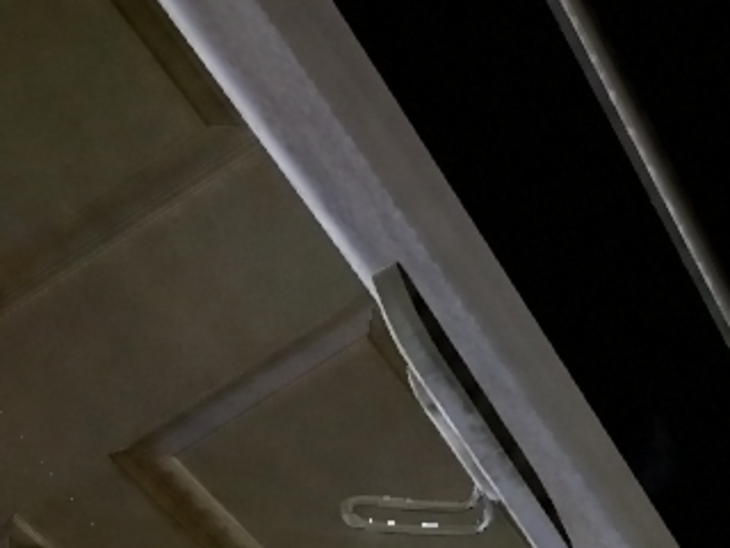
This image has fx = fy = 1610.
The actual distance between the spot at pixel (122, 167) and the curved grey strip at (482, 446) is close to 114.2 centimetres.
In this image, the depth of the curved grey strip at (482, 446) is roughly 20.2 centimetres.
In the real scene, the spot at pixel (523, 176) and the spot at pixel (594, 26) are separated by 3.7 centimetres, point to point.
